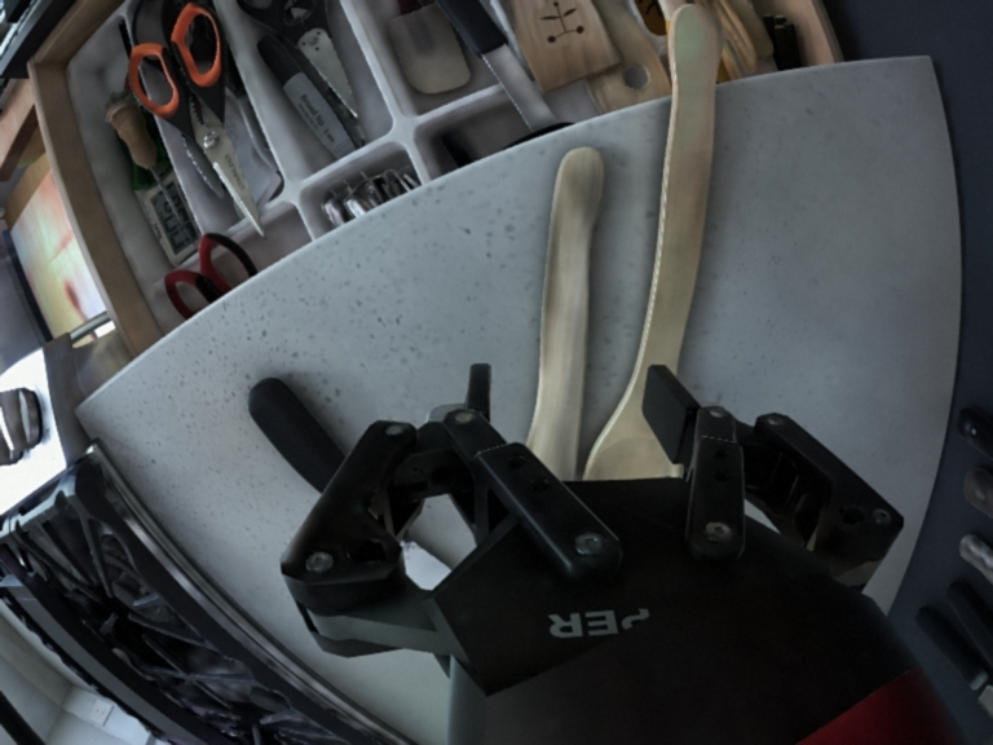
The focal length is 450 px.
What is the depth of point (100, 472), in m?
0.267
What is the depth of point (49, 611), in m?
0.291
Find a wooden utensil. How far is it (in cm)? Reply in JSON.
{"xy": [579, 212], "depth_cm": 18.8}
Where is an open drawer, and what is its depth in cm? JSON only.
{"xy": [62, 117], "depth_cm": 22.9}
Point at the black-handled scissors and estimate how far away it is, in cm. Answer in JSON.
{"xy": [318, 40], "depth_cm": 26.3}
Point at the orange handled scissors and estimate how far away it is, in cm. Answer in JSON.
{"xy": [211, 140], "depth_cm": 26.0}
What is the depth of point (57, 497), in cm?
24.2
